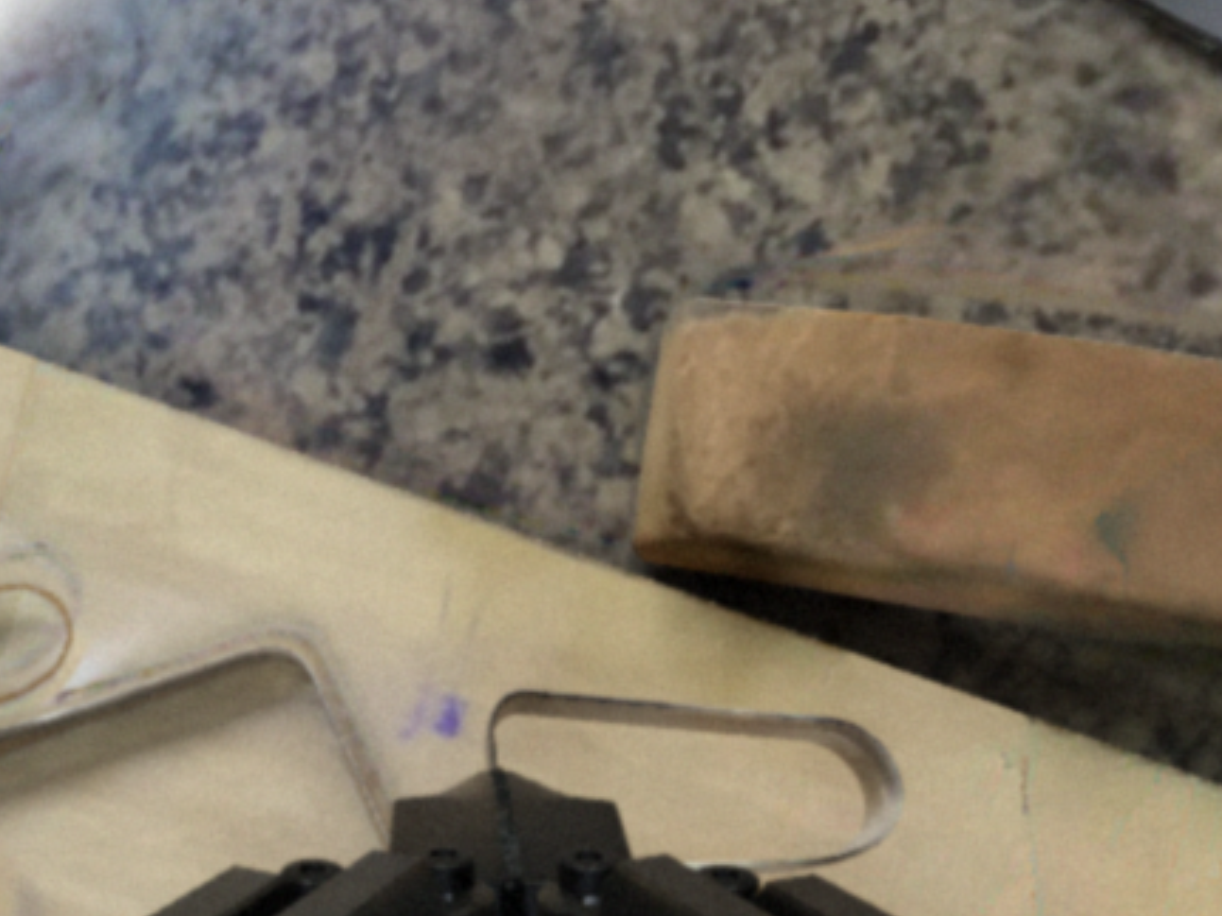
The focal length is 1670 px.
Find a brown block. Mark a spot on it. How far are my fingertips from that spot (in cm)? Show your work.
Where the fingertips would meet: pixel (495, 784), depth ≈ 23.3 cm
Brown block: pixel (891, 426), depth ≈ 27.1 cm
Forward = object depth - fingertip depth = 27.1 - 23.3 = 3.8 cm
Right of the fingertips ≈ 6.7 cm
Down from the fingertips ≈ -4.7 cm
Total distance = √(forward² + right² + down²) = √(3.8² + 6.7² + (-4.7)²) = 9.0 cm
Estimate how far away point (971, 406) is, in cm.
27.2
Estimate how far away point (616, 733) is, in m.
0.270
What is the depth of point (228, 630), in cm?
27.9
